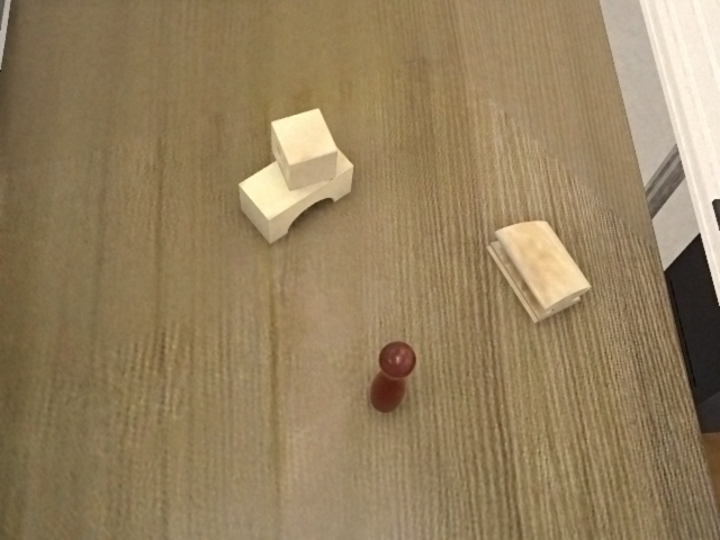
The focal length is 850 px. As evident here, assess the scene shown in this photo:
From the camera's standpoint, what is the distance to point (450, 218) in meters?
0.515

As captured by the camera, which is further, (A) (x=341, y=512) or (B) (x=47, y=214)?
(B) (x=47, y=214)

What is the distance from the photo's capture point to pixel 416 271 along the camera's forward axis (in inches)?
19.63

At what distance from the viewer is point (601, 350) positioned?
0.485 meters

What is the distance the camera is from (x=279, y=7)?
0.576 metres

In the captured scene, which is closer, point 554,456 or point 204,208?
point 554,456

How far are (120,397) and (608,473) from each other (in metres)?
0.264

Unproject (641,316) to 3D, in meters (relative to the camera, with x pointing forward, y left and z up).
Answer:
(0.496, -0.164, -0.027)

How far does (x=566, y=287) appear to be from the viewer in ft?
1.533

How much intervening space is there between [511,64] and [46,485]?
0.383 m

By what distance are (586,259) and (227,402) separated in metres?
0.227

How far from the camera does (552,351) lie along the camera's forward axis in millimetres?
483

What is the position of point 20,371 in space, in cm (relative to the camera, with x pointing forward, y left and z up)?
(45.8, 18.2, -5.5)

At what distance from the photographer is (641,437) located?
18.31 inches

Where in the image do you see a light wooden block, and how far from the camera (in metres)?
(276, 201), 0.478 metres

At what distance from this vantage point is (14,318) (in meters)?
0.471

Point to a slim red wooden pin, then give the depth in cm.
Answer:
[385,385], 42.7 cm

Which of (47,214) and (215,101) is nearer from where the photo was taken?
(47,214)

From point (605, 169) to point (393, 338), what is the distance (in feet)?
0.590
